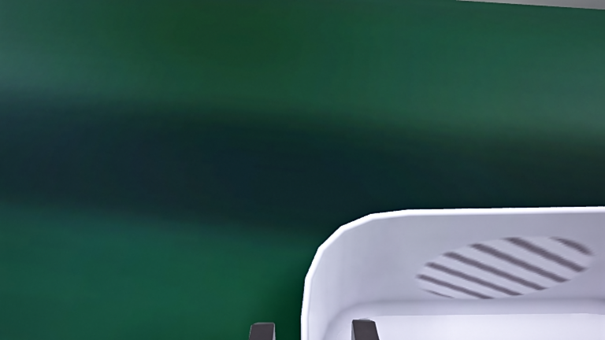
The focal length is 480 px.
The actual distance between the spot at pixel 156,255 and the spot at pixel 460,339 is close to 19.4 centimetres.
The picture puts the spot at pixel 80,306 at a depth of 29.4 centimetres.
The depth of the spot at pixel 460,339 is 27.5 centimetres.
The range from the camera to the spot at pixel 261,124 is 36.4 centimetres.
